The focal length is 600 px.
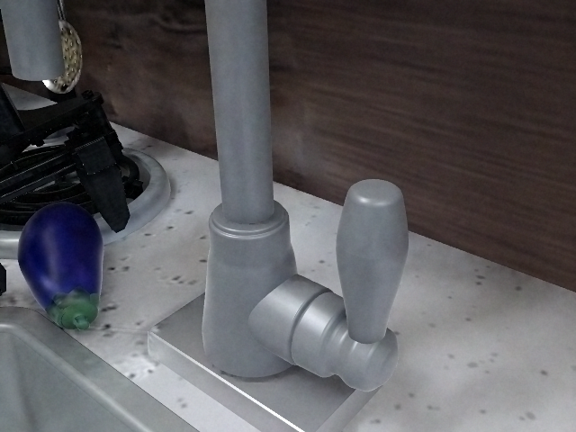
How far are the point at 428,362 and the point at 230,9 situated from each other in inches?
6.48

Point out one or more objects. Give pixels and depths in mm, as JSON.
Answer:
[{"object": "purple eggplant", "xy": [69, 299], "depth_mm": 260}, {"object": "tap lever", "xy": [381, 260], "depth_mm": 173}]

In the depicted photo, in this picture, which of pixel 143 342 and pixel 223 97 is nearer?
pixel 223 97

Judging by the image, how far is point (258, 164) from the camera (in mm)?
197

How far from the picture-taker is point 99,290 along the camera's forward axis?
10.86 inches

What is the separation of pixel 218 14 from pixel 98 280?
15.2cm

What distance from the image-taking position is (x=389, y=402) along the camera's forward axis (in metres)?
0.234

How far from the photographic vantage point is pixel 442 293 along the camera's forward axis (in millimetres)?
293

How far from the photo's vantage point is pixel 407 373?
0.811 ft

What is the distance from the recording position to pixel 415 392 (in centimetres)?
23.8

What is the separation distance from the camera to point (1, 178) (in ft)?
0.891

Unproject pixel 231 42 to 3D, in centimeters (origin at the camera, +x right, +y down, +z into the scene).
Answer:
(-1.7, -5.1, 17.6)

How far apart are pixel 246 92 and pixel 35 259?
14.6 centimetres

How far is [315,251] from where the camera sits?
0.327 metres

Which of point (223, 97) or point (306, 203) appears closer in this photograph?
point (223, 97)

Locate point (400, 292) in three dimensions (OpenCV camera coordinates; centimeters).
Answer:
(5.5, 3.8, 29.4)

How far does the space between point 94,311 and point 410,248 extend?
0.550 feet

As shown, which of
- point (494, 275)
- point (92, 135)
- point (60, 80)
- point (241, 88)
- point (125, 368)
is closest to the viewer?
point (241, 88)
